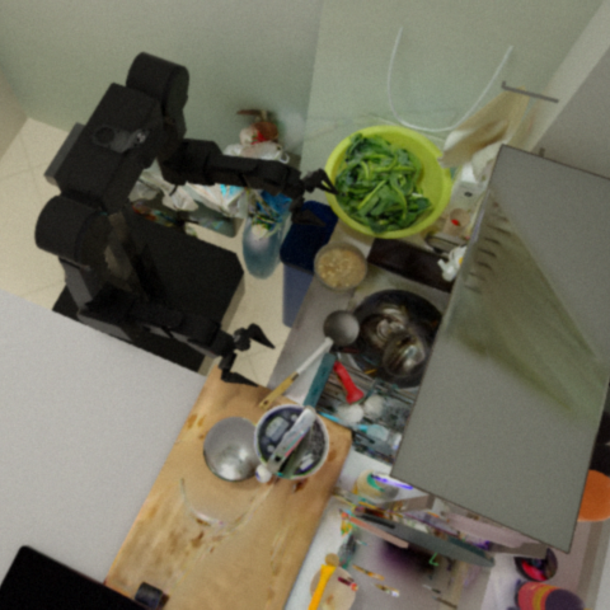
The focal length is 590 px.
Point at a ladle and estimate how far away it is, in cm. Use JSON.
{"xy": [343, 324], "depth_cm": 162.2}
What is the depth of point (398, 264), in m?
1.856
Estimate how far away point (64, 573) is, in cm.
140.0
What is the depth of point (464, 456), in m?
1.018
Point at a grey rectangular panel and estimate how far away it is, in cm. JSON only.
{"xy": [502, 346], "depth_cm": 108.4}
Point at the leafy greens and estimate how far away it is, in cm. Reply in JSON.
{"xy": [383, 149], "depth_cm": 167.6}
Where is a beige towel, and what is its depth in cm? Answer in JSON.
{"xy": [503, 123], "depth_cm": 138.2}
